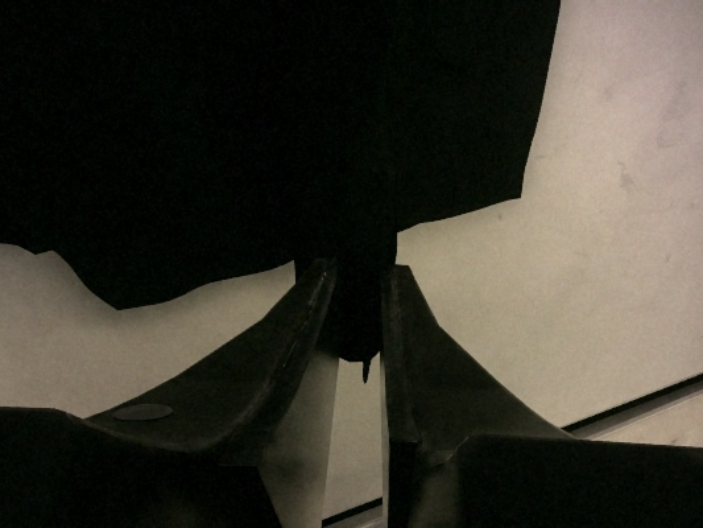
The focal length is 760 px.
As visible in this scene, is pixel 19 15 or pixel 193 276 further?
pixel 193 276

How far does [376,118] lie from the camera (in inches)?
5.64

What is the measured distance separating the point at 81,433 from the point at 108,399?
31.7 centimetres

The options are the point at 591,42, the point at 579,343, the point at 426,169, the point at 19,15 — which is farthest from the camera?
the point at 579,343

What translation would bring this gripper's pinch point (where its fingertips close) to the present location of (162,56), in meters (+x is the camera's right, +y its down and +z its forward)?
(-0.062, -0.065, 0.100)

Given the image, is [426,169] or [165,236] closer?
[165,236]

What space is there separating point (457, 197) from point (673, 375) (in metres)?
0.285

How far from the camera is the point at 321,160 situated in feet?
0.716

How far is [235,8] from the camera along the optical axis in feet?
0.854

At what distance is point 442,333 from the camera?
105mm

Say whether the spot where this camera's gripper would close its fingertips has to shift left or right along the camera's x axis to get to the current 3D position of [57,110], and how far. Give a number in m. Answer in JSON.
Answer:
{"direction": "left", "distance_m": 0.099}

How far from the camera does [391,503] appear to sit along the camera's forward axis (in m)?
0.079

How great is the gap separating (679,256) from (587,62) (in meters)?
0.171

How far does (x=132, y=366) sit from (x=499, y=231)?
201 mm

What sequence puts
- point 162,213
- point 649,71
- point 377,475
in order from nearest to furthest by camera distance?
point 162,213 → point 649,71 → point 377,475

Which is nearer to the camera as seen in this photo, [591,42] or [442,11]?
[442,11]

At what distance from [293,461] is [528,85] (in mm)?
299

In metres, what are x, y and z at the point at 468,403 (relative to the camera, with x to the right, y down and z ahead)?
(0.013, 0.015, 0.082)

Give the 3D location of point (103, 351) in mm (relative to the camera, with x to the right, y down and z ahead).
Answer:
(-106, 38, 325)

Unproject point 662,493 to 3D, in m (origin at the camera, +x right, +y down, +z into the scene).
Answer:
(0.014, 0.010, 0.033)

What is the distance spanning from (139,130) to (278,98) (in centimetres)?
5.0

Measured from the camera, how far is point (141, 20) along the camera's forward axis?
236 mm

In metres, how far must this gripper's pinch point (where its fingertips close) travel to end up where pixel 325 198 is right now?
0.073

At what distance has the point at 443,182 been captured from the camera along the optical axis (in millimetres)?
351

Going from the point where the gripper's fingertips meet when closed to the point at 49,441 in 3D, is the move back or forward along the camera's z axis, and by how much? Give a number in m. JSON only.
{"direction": "back", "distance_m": 0.108}

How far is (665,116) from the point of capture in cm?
43.3

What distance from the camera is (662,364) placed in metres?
0.534
